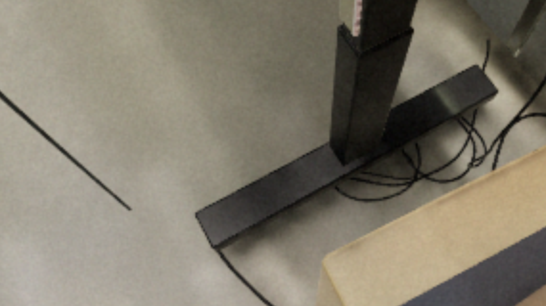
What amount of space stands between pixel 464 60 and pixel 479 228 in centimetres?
82.1

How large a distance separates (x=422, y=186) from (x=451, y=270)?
2.182ft

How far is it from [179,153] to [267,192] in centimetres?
22.2

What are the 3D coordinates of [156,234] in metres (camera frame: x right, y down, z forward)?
(-0.203, 0.149, 0.888)

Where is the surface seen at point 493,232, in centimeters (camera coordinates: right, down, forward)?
(12.2, 4.4, 24.9)

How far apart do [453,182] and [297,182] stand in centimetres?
30.4

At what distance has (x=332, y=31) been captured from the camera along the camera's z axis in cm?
103.4

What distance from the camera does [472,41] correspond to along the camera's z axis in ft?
3.272

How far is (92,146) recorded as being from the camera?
0.970 metres

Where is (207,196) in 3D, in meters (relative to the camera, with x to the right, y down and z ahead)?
(-0.114, 0.082, 0.909)

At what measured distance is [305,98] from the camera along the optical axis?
97.4cm

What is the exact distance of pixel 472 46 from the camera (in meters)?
0.992

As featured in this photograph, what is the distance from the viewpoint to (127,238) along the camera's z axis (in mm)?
890

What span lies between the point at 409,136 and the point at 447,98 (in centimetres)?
10.9

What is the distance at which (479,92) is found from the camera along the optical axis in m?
0.859

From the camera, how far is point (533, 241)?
0.245 m

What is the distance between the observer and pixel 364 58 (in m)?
0.533
